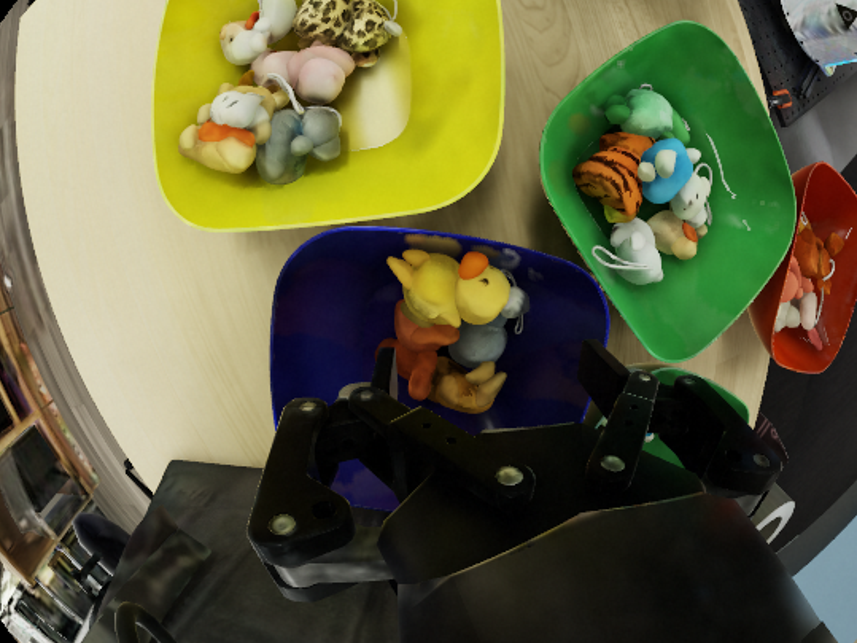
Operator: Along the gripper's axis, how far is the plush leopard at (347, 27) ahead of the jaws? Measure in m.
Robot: Around 0.071 m
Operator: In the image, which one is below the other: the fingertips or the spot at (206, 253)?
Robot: The fingertips
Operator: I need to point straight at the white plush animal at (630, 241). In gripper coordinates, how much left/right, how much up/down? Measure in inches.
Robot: 4.4 in to the right and 1.9 in up
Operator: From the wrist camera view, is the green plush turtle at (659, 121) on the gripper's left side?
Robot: No
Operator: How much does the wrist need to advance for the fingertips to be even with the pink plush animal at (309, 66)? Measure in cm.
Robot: Around 6.3 cm
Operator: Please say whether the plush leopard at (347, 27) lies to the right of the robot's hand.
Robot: No
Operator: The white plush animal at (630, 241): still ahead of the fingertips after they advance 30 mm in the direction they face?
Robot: Yes
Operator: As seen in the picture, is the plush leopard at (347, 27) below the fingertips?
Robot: No
